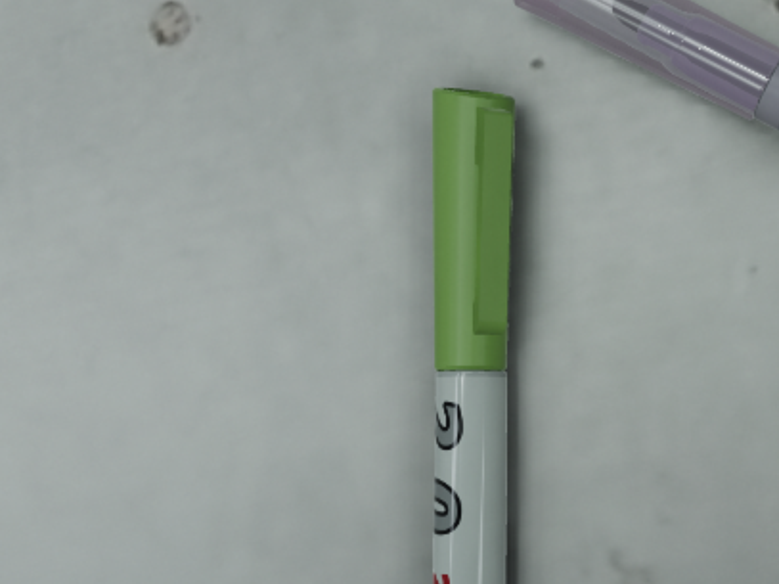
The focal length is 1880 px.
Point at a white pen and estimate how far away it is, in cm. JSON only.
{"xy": [473, 412], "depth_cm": 26.7}
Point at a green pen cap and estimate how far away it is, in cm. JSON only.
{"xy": [489, 140], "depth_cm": 27.3}
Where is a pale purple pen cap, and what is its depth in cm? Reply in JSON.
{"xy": [668, 48], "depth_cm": 27.5}
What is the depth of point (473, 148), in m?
0.275
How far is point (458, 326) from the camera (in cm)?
27.0
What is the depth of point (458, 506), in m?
0.265
